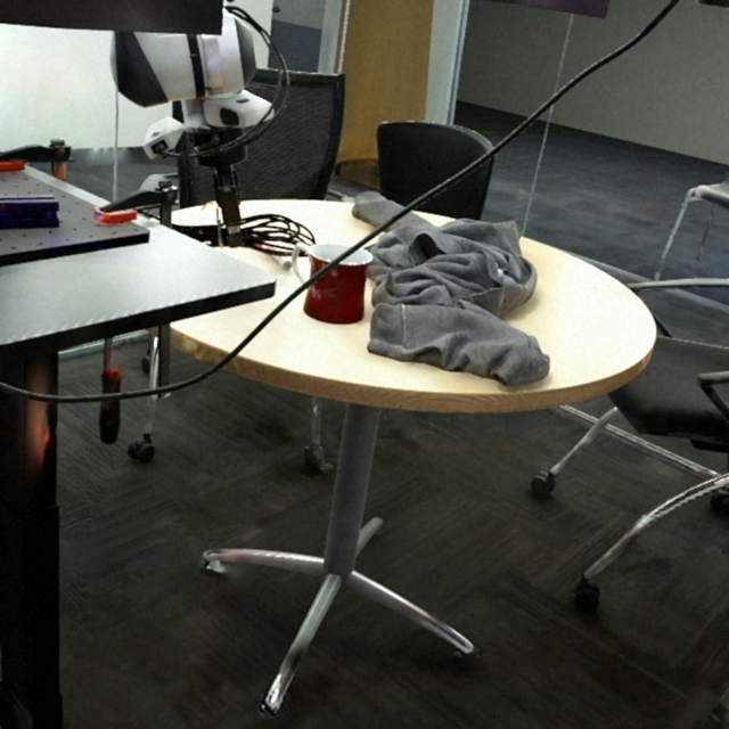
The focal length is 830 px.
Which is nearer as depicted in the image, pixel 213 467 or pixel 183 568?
pixel 183 568

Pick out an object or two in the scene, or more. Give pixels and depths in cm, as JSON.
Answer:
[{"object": "chair", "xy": [669, 378], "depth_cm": 183.8}, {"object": "grey sweatshirt", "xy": [458, 278], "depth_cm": 122.0}]

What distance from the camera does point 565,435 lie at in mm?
2623

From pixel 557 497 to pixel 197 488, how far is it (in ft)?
3.19

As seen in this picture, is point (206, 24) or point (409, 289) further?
point (409, 289)

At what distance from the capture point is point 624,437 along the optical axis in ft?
8.63

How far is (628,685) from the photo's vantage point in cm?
166.9

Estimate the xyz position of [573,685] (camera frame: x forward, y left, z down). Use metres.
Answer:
(1.648, -0.416, 0.637)

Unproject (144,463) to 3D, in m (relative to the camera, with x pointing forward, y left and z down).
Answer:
(2.135, 0.567, 0.254)

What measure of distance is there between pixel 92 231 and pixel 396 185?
2138 millimetres

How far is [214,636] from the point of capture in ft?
5.35

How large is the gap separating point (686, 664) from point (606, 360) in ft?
2.98

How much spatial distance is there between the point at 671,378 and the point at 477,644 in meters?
0.72

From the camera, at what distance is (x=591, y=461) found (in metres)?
2.49

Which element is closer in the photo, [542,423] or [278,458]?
[278,458]

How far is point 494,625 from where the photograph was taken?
1.77m

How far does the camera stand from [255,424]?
2412mm

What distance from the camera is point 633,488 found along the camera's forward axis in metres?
2.38
